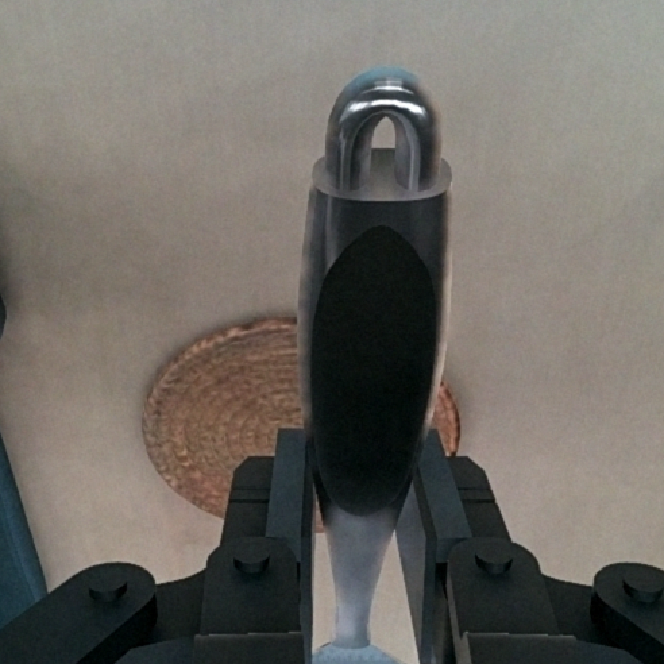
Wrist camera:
Estimate how far the point at x=278, y=57 lies from the metal ladle at pixel x=397, y=367 in the physical scene. Answer in m.
0.236
Could you check if the point at x=278, y=57 is closer to the camera than 0.1 metres?
No
From where this photo was taken, how far away is the point at x=531, y=622? Answer in m.
0.115
How far into the scene is the metal ladle at pixel x=397, y=367, counting from the camera? Answer in m.
0.109
From the camera's point of view, how much farther is the point at x=190, y=99 than the point at x=366, y=343? Answer in m.
0.227
